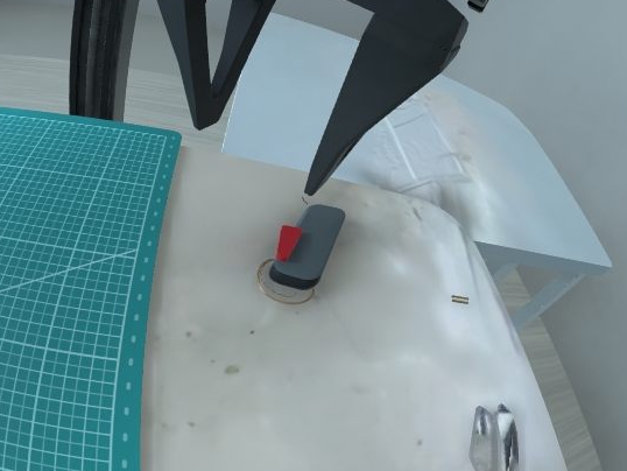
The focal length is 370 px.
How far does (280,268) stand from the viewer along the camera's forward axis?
0.556ft

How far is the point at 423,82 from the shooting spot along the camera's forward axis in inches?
3.07

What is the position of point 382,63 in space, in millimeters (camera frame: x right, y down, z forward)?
(16, -41, 80)

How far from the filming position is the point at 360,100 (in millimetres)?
92

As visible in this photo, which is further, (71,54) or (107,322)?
(71,54)

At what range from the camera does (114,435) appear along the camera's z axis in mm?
101

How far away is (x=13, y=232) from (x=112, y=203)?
55mm

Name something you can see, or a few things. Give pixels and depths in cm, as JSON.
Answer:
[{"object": "dark grey rounded slab", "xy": [298, 257], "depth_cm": 17.8}]

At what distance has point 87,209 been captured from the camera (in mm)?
160

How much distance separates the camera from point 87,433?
0.10 m

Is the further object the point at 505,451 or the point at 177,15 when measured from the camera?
the point at 505,451

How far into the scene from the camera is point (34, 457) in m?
0.08

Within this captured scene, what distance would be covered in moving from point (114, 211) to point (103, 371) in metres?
0.08

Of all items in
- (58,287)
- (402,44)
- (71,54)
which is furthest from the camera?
(71,54)

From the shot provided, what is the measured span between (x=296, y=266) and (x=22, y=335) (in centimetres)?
12.6

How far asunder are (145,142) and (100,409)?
0.16m

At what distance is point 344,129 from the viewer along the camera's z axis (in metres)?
0.10

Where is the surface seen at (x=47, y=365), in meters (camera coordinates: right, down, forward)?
(-0.099, 0.049, 0.106)
